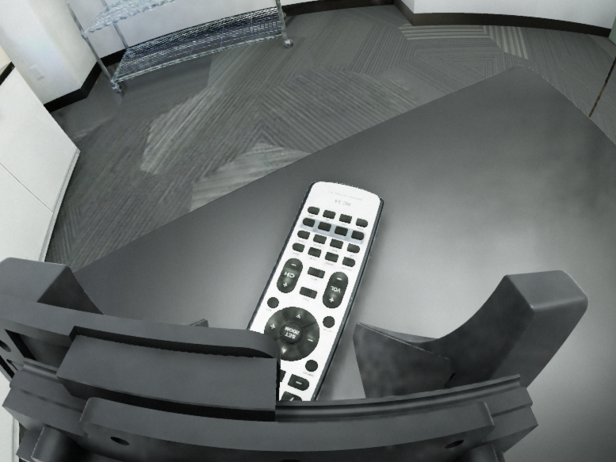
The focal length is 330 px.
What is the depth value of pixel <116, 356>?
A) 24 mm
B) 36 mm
B

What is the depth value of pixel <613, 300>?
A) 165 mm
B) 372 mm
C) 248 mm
A

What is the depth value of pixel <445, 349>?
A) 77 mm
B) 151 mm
A

